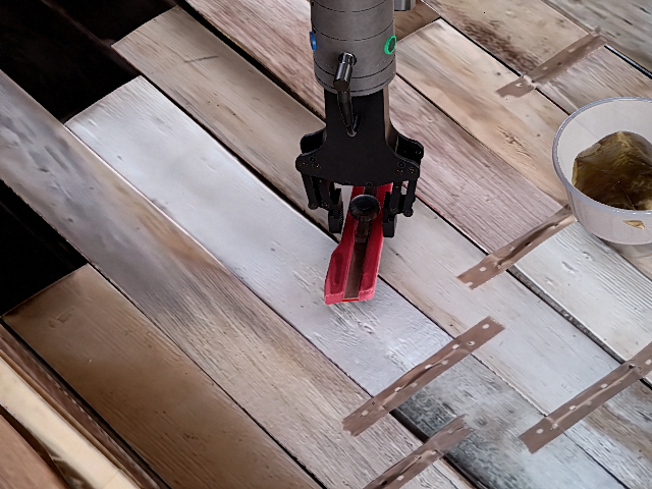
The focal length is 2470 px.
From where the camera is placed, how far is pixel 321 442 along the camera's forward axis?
1.710 metres

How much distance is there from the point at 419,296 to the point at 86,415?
26.2cm

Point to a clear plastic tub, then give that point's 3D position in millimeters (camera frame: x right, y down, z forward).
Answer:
(630,109), at (227, -101, 1844)

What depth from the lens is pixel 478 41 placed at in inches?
77.94

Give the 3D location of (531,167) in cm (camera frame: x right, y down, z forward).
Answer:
(15.6, -5.9, 187.9)

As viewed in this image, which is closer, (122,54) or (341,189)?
(341,189)

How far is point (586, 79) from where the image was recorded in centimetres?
194.5

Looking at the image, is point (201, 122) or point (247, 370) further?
point (201, 122)

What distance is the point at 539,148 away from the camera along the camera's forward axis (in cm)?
189.3

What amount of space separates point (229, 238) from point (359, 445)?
22.1 cm

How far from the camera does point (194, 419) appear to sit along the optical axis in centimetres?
172.7

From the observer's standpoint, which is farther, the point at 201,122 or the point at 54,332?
the point at 201,122

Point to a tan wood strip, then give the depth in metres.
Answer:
[210, 454], 1.706 metres

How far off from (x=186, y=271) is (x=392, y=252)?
15.3cm

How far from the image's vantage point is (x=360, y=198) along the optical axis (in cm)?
182.0

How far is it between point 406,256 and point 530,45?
9.73 inches

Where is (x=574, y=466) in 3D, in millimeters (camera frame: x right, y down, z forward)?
(169, 151, 1680)

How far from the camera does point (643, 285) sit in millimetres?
1793

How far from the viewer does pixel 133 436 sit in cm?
171.9
